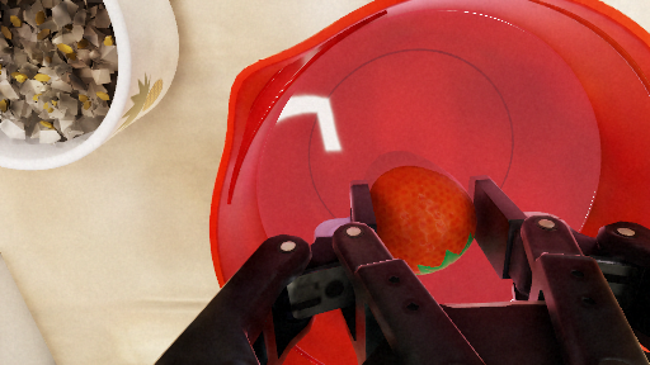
Depth ordering question: point (575,65) in front of point (258,218) relative to the camera? Write 1 for yes and 0 for no. 1
How long would a straight line from point (477,186) to point (550,19) be? I need it in centimeters. 5.9
How far apart are point (127,66) and point (53,276) in real space, point to point? I need it in centimeters. 15.5
Say the depth of point (550,19). I need it in centimeters. 11.8
Is point (111,10) less than 6 centimeters away from where the picture was taken? Write 1 for yes and 0 for no. 0
How much is the distance from point (111,10) to point (258,218)? I need it in centimeters. 8.1
